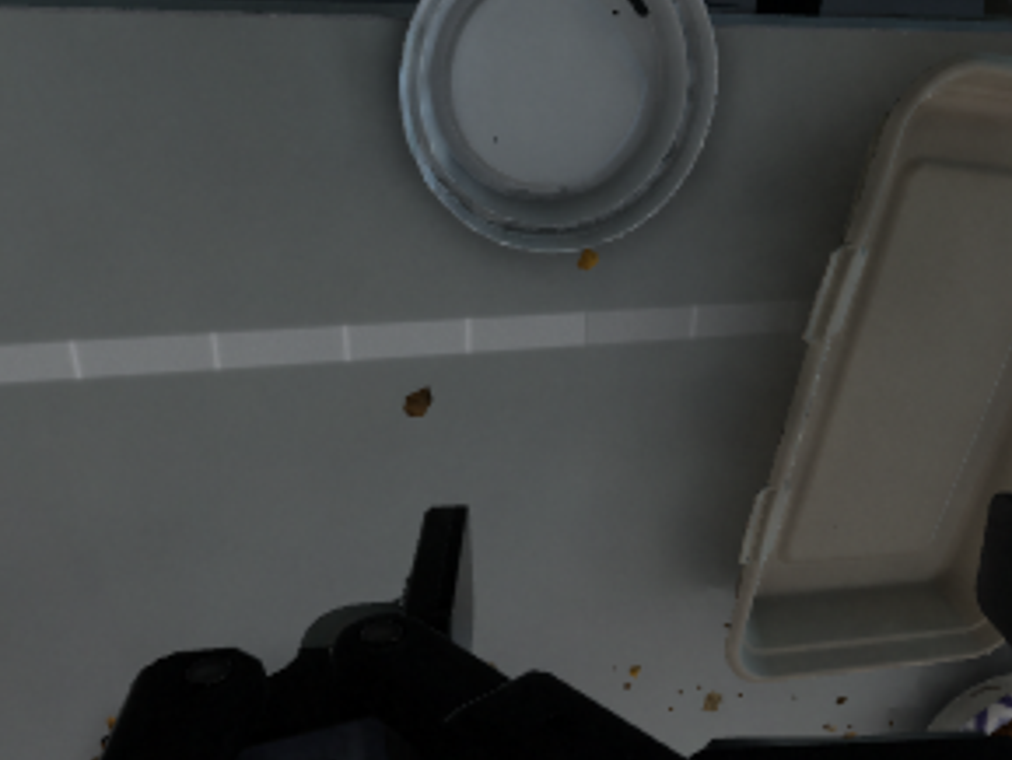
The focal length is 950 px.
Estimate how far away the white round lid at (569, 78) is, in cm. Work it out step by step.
Actual span ≈ 9.2 cm
Edge pixels: (399, 78), (717, 78)
Span in the image = 717 - 399 = 318 px
Depth = focal length * actual span / span in the image = 950 * 9.2 / 318 = 27.5 cm
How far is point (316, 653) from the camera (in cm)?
11.7
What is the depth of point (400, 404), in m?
0.322
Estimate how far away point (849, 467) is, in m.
0.365
